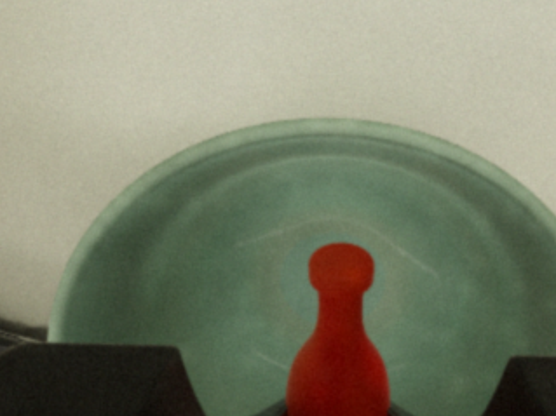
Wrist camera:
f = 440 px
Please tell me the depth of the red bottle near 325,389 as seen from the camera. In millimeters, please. 117 millimeters
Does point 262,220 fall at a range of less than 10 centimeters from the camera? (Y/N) N
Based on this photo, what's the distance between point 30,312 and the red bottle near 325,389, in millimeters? 187 millimeters
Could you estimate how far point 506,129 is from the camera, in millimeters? 182 millimeters
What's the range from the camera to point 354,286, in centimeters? 10.5 centimeters
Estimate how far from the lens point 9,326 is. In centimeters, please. 24.9 centimeters
